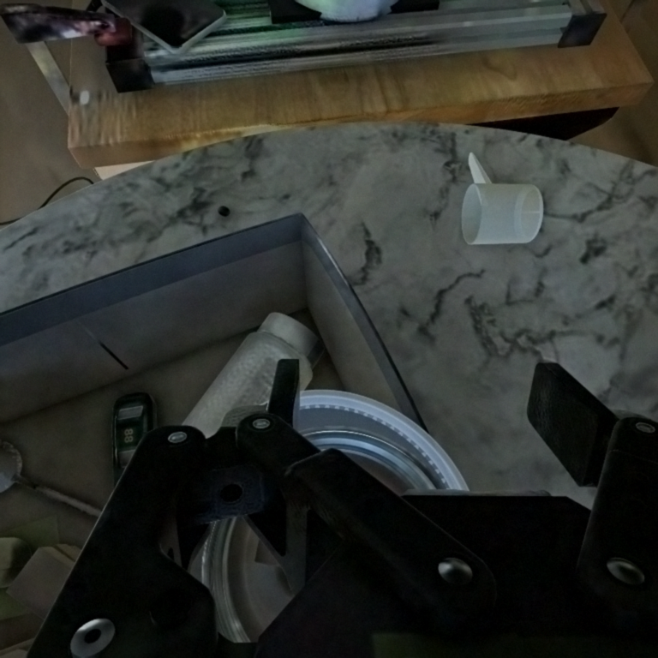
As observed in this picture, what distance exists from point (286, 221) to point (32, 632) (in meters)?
0.279

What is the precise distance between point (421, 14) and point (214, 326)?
0.398 m

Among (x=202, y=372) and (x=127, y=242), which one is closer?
(x=202, y=372)

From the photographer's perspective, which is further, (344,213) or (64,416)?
(344,213)

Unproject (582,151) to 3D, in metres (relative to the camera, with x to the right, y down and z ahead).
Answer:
(0.228, -0.160, 0.435)

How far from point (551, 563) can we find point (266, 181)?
1.257 ft

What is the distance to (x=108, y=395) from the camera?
0.336 metres

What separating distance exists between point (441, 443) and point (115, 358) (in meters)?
0.224

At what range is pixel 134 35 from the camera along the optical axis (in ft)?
1.541

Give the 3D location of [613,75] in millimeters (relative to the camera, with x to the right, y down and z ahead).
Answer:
(304, -271, 516)

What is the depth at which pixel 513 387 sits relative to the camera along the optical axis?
34.8cm

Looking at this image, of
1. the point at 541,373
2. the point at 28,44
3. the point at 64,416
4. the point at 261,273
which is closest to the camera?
the point at 541,373

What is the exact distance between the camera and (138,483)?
0.093m

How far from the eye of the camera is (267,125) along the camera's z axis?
0.478 metres

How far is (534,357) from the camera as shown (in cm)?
35.7

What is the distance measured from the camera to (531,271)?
0.386 metres

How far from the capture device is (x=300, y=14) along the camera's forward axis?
47.4 cm
